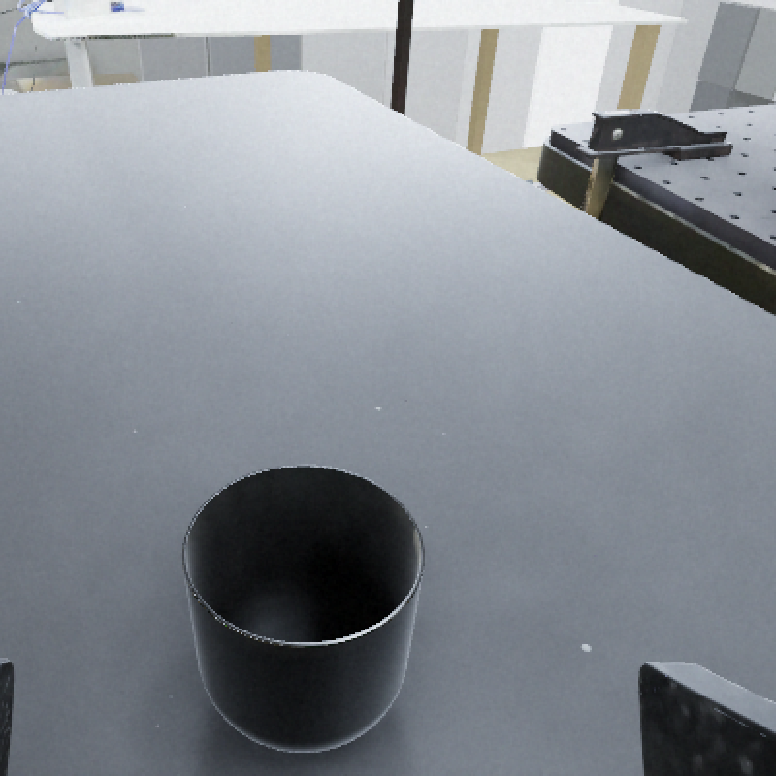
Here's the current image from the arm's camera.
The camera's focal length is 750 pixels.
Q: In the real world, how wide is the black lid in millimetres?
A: Just about 47 mm.
